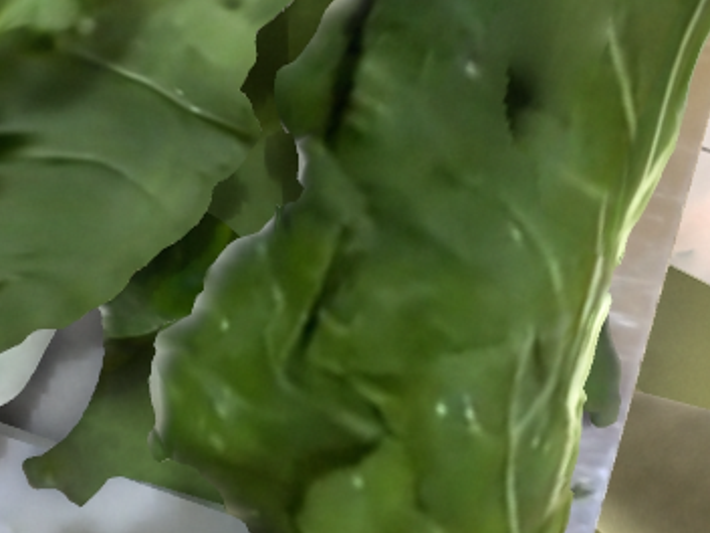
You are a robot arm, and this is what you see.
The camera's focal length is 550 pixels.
range to the large green leafy vegetable at x=565, y=1 - 11 centimetres
depth to the surface at x=600, y=322 - 12 centimetres
greater camera distance (the surface at x=21, y=531, the surface at x=172, y=97) - The surface at x=21, y=531
camera-to-surface at x=616, y=83 distance - 11 centimetres
lens-to-surface at x=408, y=291 distance - 12 centimetres
